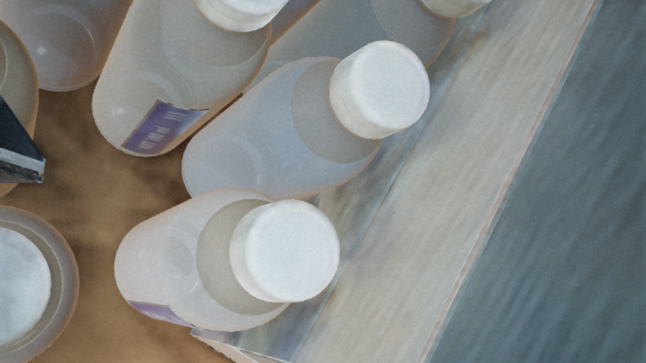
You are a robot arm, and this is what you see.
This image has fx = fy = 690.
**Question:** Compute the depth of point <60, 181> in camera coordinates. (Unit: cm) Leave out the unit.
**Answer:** 37.9

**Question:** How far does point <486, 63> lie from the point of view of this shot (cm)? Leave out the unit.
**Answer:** 27.3

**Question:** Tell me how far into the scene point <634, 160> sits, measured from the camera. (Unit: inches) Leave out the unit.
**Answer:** 6.3

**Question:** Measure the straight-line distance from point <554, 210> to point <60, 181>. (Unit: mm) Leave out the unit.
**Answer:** 289

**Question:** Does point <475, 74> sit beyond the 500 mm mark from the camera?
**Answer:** no

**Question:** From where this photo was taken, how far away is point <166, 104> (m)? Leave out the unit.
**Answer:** 0.280

